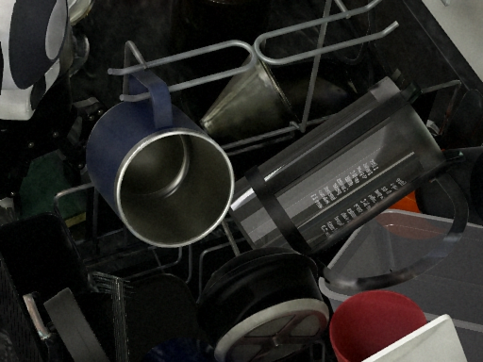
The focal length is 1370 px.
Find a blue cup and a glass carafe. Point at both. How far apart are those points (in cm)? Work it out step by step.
Blue cup: at (135, 172), depth ~ 105.3 cm
Glass carafe: at (355, 178), depth ~ 114.5 cm
Difference across the image ~ 17.7 cm
Depth difference = 114.5 - 105.3 = 9.2 cm
Distance = sqrt(difference across the image**2 + depth difference**2) = sqrt(17.7**2 + 9.2**2) = 19.9 cm
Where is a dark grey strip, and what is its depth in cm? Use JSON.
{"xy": [77, 336], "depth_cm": 101.2}
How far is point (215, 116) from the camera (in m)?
1.364
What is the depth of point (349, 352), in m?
1.123
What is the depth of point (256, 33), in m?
1.421
